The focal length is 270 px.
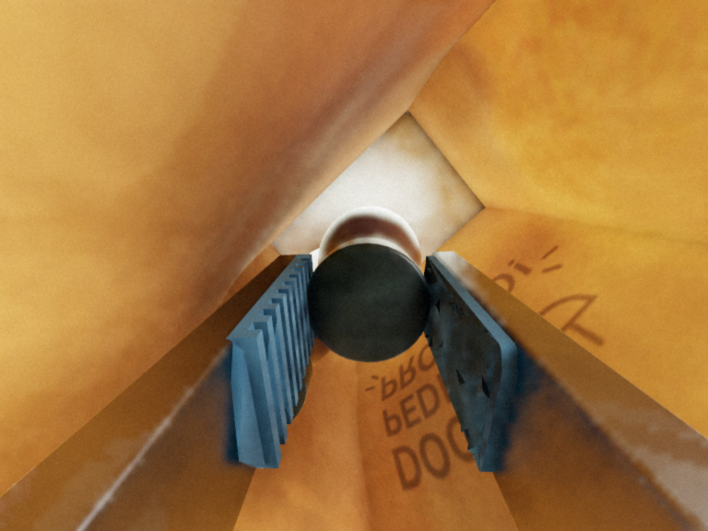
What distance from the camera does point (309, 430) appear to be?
0.12 meters

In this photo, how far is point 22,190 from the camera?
1.21 inches

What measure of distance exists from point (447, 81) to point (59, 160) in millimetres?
195

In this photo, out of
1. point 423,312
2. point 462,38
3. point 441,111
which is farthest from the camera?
point 441,111

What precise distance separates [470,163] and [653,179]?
0.442 ft

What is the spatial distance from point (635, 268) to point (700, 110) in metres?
0.06

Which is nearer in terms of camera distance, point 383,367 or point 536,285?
point 536,285

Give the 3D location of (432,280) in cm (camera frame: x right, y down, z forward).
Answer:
(1.8, 0.4, 6.2)

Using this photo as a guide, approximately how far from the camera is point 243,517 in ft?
0.24

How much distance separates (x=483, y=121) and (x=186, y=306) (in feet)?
0.58

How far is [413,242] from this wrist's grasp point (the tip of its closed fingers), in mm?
39

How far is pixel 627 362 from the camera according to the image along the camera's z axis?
0.316 ft

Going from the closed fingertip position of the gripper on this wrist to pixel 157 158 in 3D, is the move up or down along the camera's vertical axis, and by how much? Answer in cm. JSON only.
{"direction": "up", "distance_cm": 2.5}

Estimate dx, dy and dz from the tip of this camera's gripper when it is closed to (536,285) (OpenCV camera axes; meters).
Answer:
(0.094, 0.003, 0.067)

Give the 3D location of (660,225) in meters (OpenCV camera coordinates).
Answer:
(0.116, -0.015, 0.101)

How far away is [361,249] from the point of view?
2.48 inches

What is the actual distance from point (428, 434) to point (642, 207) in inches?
5.38

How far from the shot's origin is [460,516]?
111mm

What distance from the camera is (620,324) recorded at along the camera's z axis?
0.339 ft

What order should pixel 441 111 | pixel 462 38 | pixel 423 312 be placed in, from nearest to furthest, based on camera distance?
pixel 423 312 < pixel 462 38 < pixel 441 111

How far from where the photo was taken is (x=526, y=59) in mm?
101

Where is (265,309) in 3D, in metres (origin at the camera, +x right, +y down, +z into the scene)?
(-0.014, 0.007, 0.042)

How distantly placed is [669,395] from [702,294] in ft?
0.12

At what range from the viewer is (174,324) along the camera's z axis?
0.08 meters

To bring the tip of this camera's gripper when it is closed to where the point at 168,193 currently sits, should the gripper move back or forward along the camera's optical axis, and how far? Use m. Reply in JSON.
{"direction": "back", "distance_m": 0.028}

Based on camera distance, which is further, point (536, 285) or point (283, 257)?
point (536, 285)

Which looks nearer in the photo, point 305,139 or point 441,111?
point 305,139
